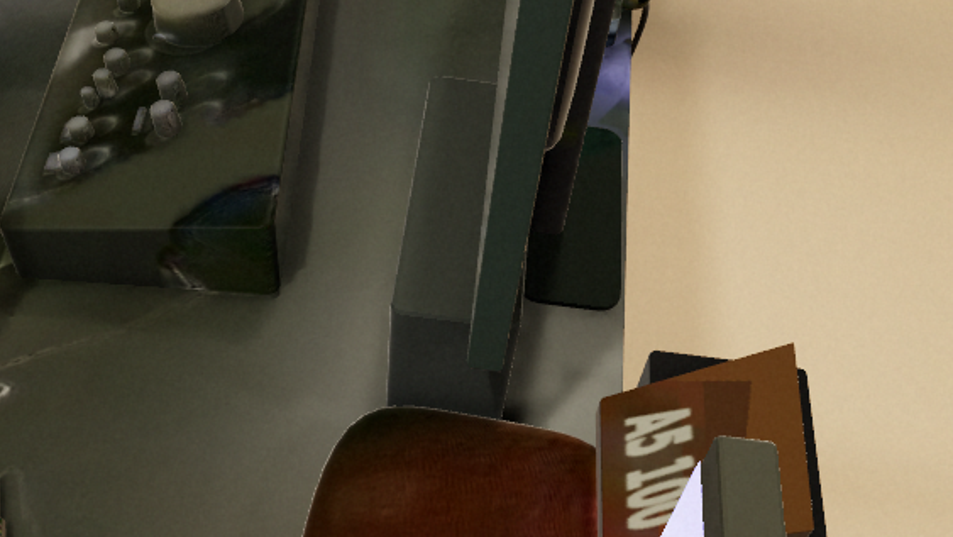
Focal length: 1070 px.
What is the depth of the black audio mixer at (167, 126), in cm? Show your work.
Physical size ≈ 15.3 cm
Endpoints: (39, 109), (299, 145)
Apparent size = √((299 − 39)² + (145 − 109)²) = 262 px
Distance from the camera = focal length × physical size / apparent size = 1070 × 15.3 / 262 = 62.5 cm
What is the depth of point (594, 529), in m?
0.507
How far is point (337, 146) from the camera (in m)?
0.711
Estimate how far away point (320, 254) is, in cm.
65.3
